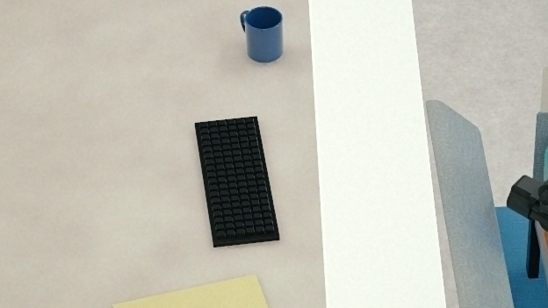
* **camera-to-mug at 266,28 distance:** 4.75 meters.
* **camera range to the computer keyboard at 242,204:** 4.38 meters.
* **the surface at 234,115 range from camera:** 4.61 meters.
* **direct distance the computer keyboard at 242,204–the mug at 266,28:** 0.53 meters.
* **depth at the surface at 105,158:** 4.52 meters.
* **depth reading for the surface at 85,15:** 4.87 meters.
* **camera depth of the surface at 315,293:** 4.22 meters.
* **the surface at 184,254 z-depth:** 4.31 meters.
